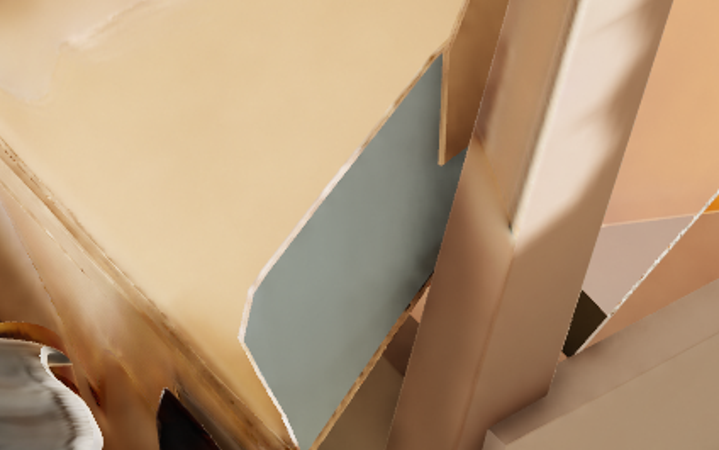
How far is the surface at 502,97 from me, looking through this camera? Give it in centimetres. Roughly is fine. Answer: 157 centimetres
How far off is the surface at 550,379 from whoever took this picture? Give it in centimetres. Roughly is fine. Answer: 170 centimetres
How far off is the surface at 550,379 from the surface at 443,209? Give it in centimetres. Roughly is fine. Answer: 9 centimetres
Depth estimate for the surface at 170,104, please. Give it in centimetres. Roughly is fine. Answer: 175 centimetres
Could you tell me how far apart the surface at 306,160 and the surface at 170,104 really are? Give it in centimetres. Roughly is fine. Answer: 7 centimetres
